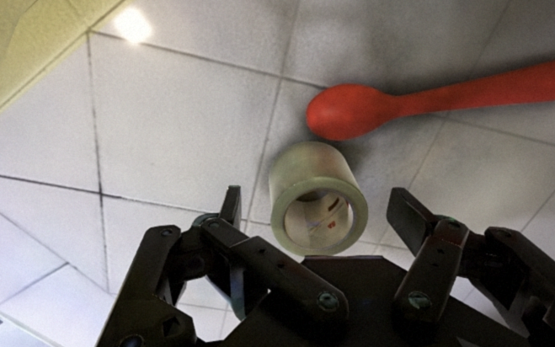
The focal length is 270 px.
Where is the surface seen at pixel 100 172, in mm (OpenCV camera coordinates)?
(-123, -1, 191)

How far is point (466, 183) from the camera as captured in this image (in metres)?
0.200

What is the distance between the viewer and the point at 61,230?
21.4 cm

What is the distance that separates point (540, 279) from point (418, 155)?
0.107 metres

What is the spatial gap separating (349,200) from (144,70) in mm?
138

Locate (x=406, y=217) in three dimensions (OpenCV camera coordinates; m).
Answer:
(0.067, 0.023, 0.143)

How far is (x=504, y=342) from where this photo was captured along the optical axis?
0.244 feet

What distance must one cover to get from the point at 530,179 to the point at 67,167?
0.327m

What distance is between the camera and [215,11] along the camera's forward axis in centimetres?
14.6

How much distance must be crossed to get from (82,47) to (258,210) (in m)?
0.148

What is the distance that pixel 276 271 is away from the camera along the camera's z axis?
0.278 feet

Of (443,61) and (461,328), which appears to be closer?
(461,328)

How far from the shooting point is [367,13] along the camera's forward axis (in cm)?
14.8

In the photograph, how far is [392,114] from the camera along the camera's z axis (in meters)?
0.164

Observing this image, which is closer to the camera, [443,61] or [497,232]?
[497,232]

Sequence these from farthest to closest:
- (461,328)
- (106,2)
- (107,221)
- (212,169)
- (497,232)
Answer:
1. (107,221)
2. (212,169)
3. (106,2)
4. (497,232)
5. (461,328)

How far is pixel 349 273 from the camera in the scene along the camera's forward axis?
9.6cm
